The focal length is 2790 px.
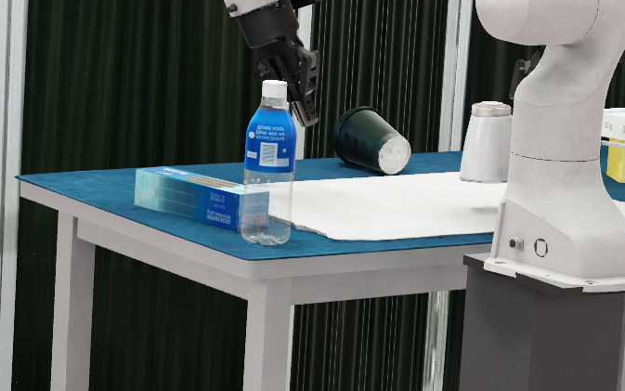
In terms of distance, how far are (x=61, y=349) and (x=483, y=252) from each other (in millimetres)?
653

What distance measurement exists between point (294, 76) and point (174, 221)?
282 millimetres

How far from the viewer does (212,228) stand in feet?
11.81

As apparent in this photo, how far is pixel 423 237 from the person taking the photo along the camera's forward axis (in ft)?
11.88

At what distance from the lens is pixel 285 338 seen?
352.3 centimetres

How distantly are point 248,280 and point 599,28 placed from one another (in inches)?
21.63

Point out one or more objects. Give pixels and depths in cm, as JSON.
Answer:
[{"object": "clear plastic bottle", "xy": [273, 131], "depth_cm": 347.9}, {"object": "black cup", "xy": [365, 149], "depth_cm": 409.1}, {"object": "blue wafer box", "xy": [211, 195], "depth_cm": 361.4}]

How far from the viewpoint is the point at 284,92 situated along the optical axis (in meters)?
3.49

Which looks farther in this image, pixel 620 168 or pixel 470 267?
pixel 620 168

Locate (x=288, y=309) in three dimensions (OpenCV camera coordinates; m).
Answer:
(-0.030, 0.144, 3.518)

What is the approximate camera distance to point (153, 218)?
3646mm

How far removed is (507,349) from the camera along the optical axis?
3.44m

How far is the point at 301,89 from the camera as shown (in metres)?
3.75

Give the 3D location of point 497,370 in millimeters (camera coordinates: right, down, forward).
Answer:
(229, 216, 3456)

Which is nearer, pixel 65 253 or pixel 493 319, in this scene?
pixel 493 319

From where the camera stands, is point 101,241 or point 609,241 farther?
point 101,241

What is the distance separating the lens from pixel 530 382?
3406 millimetres

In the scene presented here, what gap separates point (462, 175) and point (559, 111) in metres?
0.43
